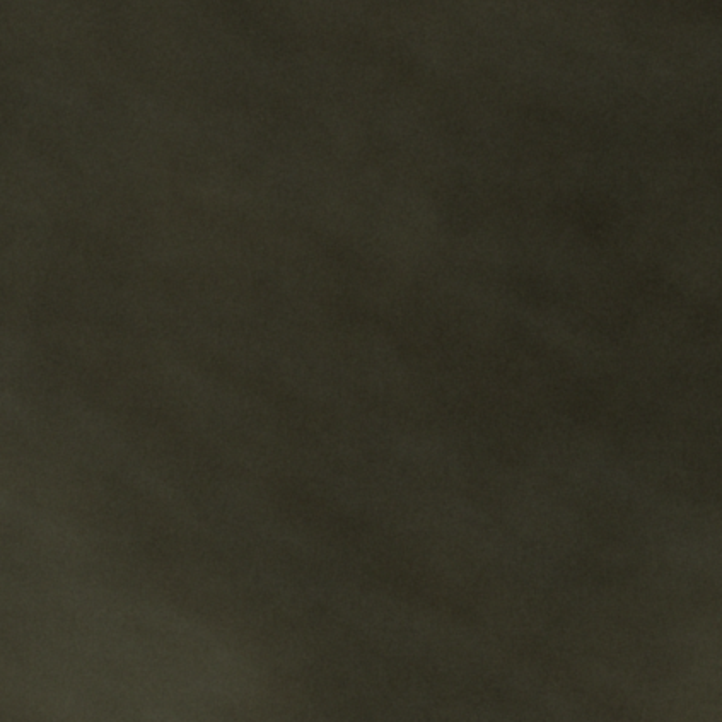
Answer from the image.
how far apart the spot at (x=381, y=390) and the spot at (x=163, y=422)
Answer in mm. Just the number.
23
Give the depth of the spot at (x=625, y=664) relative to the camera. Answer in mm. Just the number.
172
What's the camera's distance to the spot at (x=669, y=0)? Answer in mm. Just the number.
156
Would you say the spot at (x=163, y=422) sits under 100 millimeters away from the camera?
Nope
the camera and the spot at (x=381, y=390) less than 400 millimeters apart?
Yep
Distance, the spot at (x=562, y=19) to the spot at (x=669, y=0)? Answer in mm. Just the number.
11
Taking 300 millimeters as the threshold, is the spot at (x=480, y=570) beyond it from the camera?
Nope
